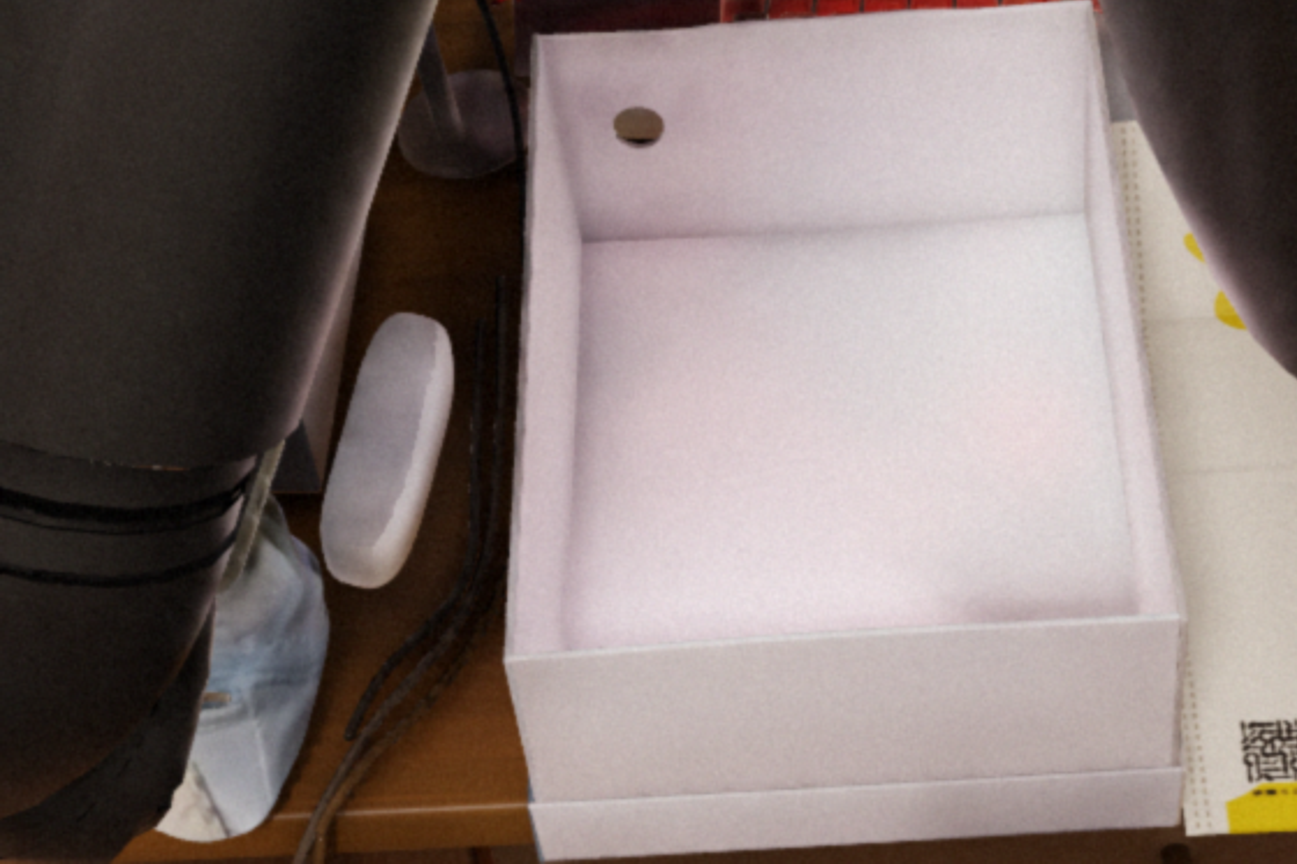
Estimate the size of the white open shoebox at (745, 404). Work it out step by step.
Physical size ≈ 20.5 cm
Edges: (516, 418), (1150, 381)
Size in pixels = √((1150 − 516)² + (418 − 381)²) = 635 px
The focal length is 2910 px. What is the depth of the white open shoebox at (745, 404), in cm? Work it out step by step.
Distance from the camera = focal length × physical size / size in pixels = 2910 × 20.5 / 635 = 93.9 cm
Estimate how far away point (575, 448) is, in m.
1.036
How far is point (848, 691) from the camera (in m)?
0.861
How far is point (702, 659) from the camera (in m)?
0.847
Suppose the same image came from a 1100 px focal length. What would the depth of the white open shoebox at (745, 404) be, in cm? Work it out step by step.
Distance from the camera = focal length × physical size / size in pixels = 1100 × 20.5 / 635 = 35.5 cm
